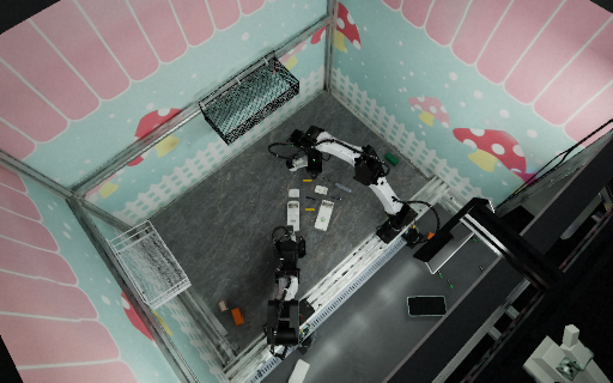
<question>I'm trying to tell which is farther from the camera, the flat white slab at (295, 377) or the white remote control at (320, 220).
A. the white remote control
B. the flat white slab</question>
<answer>A</answer>
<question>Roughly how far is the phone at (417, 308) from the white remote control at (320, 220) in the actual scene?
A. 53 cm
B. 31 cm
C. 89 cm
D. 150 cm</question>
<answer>A</answer>
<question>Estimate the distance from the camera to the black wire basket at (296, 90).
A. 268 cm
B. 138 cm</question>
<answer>B</answer>
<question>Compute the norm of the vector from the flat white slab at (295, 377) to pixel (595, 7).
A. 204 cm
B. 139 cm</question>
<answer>B</answer>
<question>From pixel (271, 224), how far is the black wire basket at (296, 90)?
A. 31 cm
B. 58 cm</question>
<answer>B</answer>
